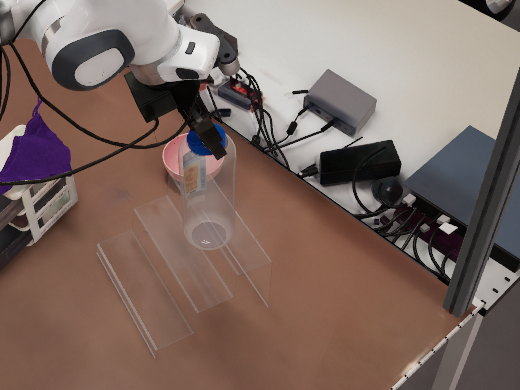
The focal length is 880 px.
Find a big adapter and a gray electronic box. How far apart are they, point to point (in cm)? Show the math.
Big adapter: at (379, 167), depth ≈ 190.4 cm
Gray electronic box: at (329, 101), depth ≈ 203.6 cm
Gap in the image plane ≈ 18.4 cm
Depth gap = 203.6 − 190.4 = 13.2 cm
Distance = √(gap in the image plane² + depth gap²) = √(18.4² + 13.2²) = 22.6 cm
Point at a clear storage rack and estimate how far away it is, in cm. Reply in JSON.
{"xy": [178, 274], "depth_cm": 165.7}
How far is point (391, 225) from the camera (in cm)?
183.7
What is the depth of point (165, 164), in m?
1.88
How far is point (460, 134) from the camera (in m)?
1.95
